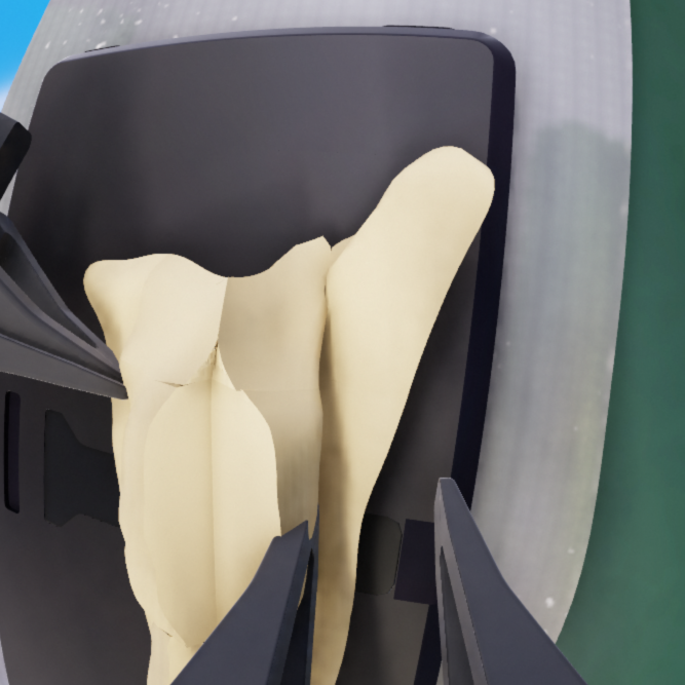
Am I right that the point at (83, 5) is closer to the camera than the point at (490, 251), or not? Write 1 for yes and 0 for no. 0
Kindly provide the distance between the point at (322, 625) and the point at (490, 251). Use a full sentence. Taking depth into account, the point at (322, 625) and the point at (490, 251) are 11.5 cm apart.
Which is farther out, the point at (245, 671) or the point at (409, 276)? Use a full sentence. When the point at (245, 671) and the point at (409, 276) are compared by camera distance, the farther is the point at (409, 276).
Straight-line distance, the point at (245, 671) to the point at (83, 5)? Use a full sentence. The point at (245, 671) and the point at (83, 5) sit about 27.5 cm from each other.
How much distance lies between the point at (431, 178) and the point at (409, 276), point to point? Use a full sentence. A string stretched from the point at (431, 178) to the point at (409, 276) would measure 2.4 cm.
